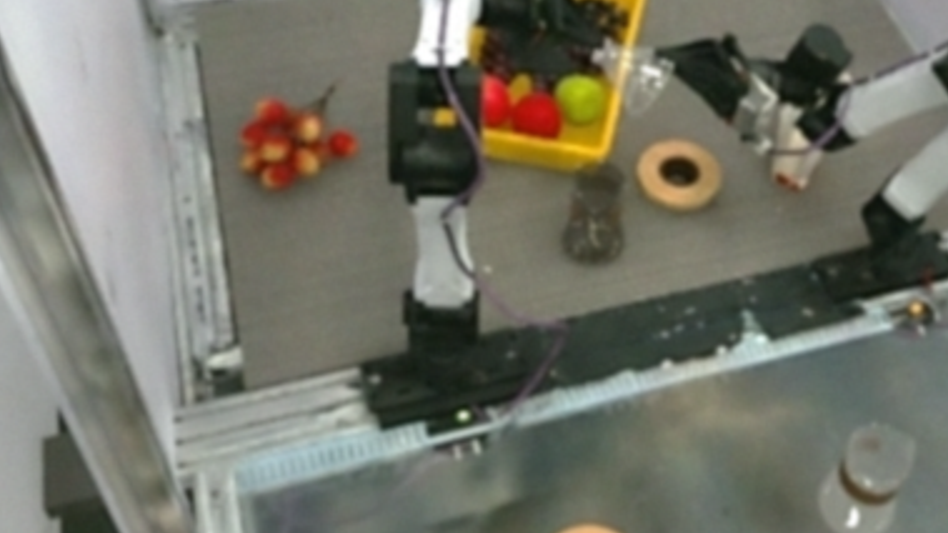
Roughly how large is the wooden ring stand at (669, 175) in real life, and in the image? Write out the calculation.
Real size ≈ 11.7 cm
Endpoints: (638, 175), (719, 175)
Size in pixels = 719 - 638 = 81 px
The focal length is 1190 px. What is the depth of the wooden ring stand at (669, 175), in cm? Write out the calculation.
Depth = focal length · real size / size in pixels = 1190 · 11.7 / 81 = 171.9 cm
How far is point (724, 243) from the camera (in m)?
1.65
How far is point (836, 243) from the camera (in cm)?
167.4
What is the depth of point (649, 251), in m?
1.63
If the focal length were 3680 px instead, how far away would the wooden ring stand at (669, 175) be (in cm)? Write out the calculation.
Depth = focal length · real size / size in pixels = 3680 · 11.7 / 81 = 531.6 cm
